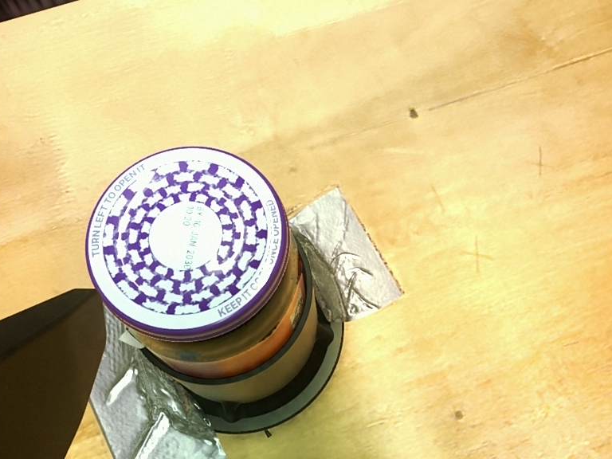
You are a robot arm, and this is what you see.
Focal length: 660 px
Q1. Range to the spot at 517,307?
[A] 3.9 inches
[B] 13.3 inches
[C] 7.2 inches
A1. B

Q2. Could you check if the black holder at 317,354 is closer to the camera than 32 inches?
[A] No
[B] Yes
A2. B

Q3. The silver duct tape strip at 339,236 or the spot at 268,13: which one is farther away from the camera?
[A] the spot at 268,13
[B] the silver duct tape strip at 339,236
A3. A

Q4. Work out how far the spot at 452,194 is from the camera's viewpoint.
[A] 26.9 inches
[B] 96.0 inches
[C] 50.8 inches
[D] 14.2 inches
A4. D

